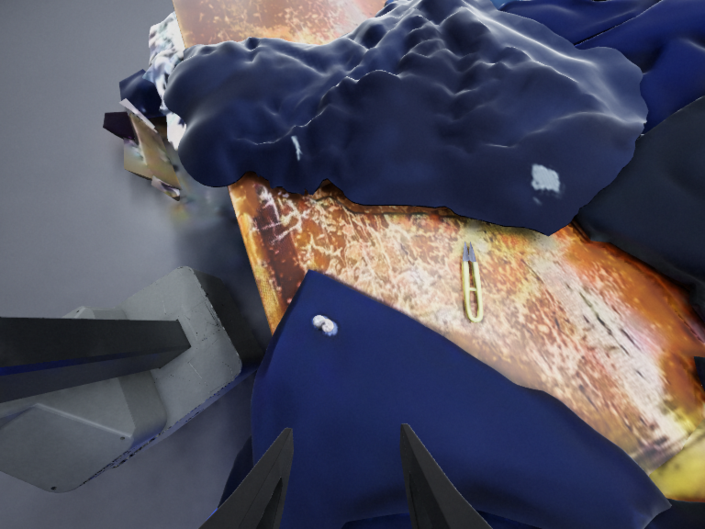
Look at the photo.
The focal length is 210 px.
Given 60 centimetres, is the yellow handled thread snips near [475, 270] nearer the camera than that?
yes

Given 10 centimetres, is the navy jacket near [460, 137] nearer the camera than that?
no

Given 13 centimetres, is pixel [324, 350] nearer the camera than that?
no

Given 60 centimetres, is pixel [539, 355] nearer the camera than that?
yes

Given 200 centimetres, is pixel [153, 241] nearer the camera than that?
yes

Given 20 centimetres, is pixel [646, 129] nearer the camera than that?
no

